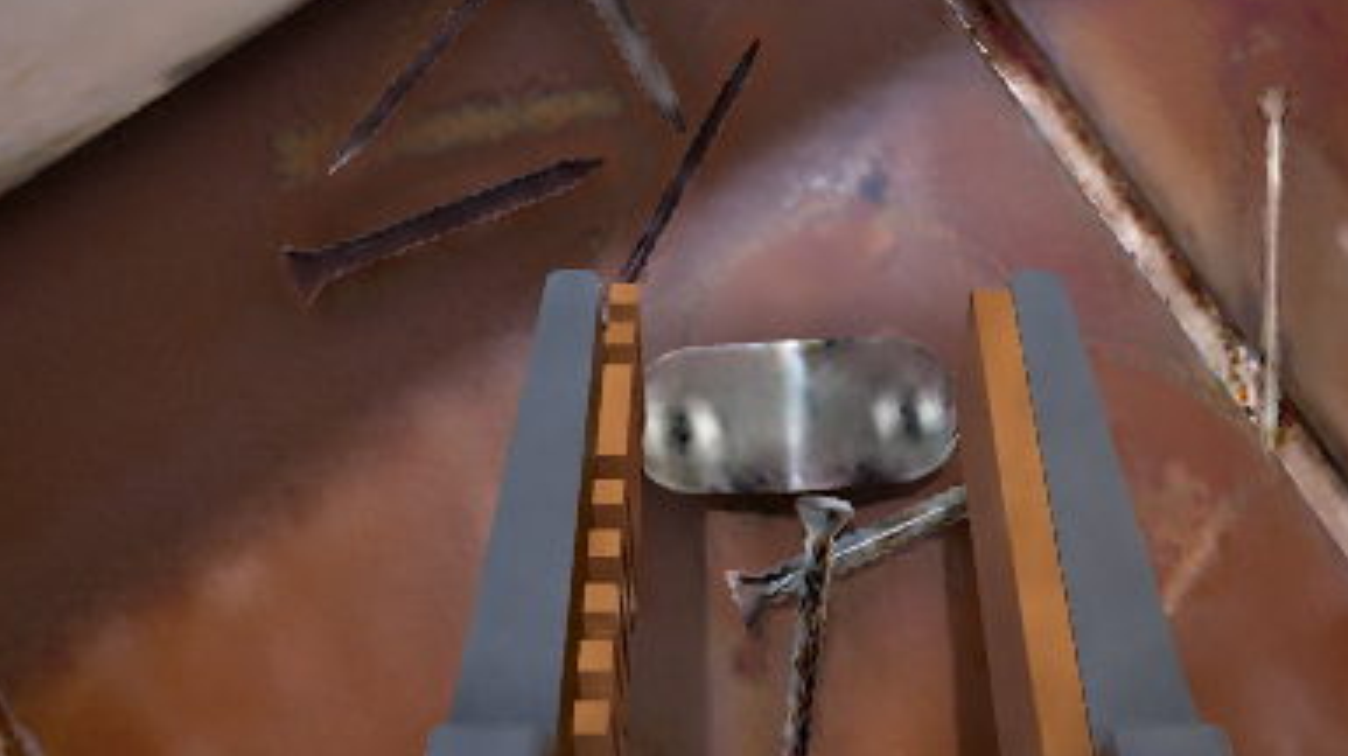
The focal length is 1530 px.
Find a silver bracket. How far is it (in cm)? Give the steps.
Position in the image: (870, 418)
Edge pixels: (794, 339), (804, 489)
Apparent size = √((804 − 794)² + (489 − 339)²) = 150 px
Actual size ≈ 1.5 cm
Depth = focal length × actual size ÷ apparent size = 1530 × 1.5 ÷ 150 = 15.3 cm
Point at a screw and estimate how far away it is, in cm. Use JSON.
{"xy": [898, 526], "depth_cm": 16.0}
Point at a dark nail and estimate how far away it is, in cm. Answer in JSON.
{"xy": [635, 267], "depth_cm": 16.5}
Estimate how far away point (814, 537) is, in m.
0.156
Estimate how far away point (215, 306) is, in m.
0.168
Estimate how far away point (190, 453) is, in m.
0.165
